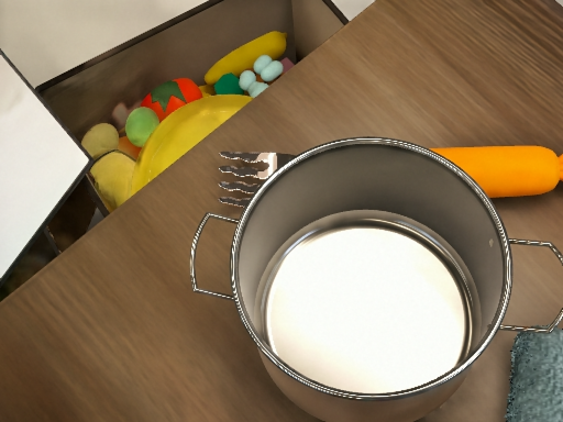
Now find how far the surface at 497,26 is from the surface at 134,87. 25 inches.
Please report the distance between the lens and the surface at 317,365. 15 inches.
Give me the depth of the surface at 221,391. 15 inches.
